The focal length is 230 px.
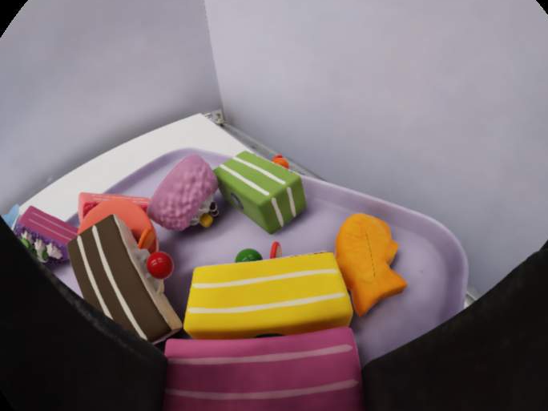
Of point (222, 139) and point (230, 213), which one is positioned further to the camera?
point (222, 139)

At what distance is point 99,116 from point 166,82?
0.567 feet

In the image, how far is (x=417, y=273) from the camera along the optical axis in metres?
0.106

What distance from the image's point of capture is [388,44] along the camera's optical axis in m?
0.131

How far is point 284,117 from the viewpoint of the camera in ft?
1.033

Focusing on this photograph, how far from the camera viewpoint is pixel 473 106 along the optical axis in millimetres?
98

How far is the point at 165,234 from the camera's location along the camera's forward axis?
16.1 cm

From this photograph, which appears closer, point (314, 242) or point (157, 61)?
point (314, 242)

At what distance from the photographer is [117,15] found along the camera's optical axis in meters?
0.288

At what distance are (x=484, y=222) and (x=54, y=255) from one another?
347mm

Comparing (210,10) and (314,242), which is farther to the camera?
(210,10)

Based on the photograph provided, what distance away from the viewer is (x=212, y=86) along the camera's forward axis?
49.6 centimetres

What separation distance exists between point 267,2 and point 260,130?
0.737 ft

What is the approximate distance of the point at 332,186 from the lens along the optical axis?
15.7 cm

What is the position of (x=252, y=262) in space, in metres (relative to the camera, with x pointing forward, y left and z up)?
(0.097, 0.009, -0.025)

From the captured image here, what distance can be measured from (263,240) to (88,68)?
0.538 meters

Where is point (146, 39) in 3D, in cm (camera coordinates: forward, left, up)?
(35.6, 28.2, 36.5)

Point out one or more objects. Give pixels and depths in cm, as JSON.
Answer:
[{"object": "green striped cake", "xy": [279, 197], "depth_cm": 13.5}, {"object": "pink striped cake", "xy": [227, 397], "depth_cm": 5.1}, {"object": "orange fish", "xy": [362, 249], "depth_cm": 10.9}]
